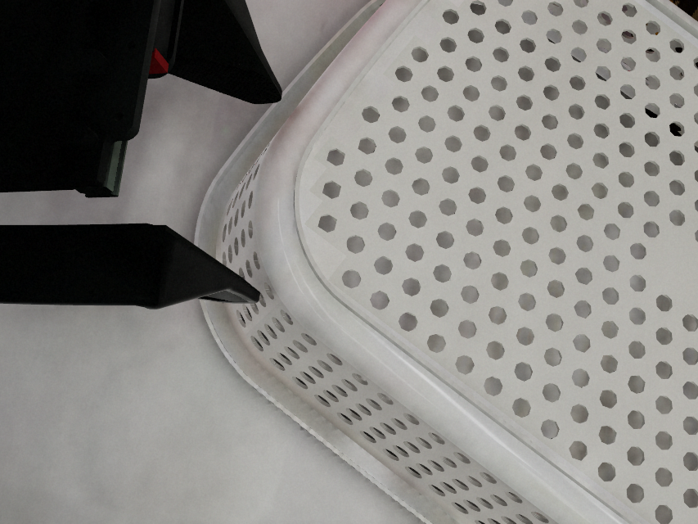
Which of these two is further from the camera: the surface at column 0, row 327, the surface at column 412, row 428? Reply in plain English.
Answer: Looks like the surface at column 0, row 327.
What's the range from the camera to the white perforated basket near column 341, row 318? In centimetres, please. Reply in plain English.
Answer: Roughly 25.8 cm.
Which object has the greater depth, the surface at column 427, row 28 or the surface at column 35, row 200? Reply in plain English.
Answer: The surface at column 35, row 200 is deeper.
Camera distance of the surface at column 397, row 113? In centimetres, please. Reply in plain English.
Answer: Roughly 28.1 cm.
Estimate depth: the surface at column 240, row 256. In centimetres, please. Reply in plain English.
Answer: It's 29.5 cm away.
